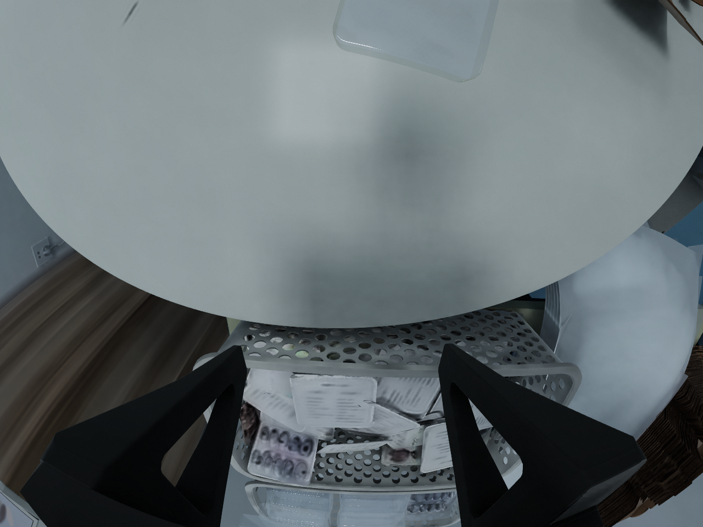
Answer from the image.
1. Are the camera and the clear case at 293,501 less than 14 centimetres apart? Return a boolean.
false
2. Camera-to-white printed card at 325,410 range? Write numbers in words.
twenty-three centimetres
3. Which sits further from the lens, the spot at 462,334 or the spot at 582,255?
the spot at 462,334
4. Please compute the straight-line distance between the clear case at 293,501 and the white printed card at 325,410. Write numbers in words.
fifteen centimetres
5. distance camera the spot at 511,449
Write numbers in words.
twenty-five centimetres
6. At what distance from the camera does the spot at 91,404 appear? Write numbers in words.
forty-two centimetres
